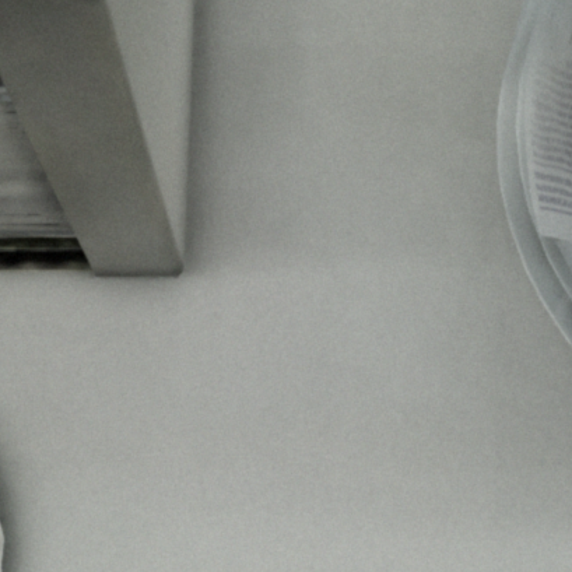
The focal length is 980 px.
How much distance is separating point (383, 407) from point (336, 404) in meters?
0.01

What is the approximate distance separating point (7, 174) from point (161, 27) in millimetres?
52

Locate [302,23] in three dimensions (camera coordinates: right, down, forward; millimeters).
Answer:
(6, -85, 320)

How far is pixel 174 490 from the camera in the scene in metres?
0.25

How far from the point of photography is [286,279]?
279 mm

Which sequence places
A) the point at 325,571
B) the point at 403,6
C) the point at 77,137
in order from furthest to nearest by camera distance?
the point at 403,6 → the point at 325,571 → the point at 77,137

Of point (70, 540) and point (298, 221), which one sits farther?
point (298, 221)

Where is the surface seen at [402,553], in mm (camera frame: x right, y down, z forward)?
(29, 67, 243)

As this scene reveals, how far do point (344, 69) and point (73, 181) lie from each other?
0.11 metres

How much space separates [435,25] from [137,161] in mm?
135

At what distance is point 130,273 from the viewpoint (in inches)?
10.91

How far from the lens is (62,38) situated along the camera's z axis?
19.0 centimetres

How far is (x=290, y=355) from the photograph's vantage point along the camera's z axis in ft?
0.88

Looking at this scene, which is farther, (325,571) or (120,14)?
(325,571)

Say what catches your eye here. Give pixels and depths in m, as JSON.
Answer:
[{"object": "napkin holder", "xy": [83, 66], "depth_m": 0.197}]

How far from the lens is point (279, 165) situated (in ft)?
0.97

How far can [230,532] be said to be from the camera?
0.810ft

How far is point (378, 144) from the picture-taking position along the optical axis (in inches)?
11.74
